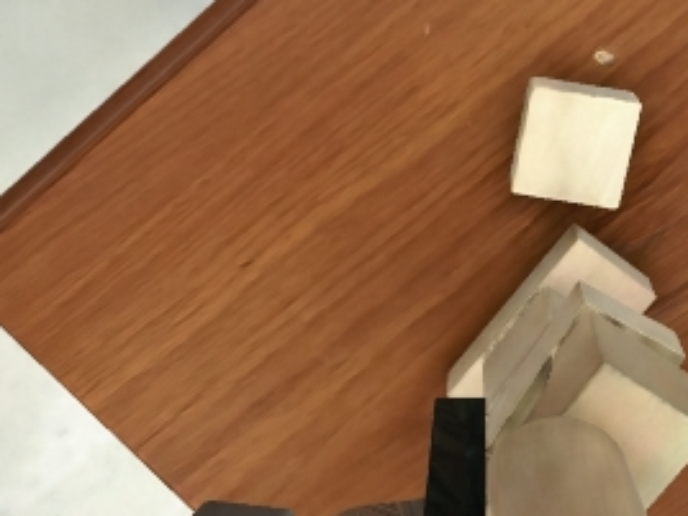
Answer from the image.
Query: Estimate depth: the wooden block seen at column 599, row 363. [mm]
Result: 235 millimetres.
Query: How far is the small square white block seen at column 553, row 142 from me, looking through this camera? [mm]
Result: 290 millimetres.
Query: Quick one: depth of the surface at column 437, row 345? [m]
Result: 0.332 metres.
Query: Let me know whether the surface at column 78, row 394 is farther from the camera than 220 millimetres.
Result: Yes.
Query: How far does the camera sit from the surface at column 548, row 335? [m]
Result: 0.273 metres.
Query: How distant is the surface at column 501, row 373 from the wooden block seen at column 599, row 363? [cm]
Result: 6.0 centimetres.
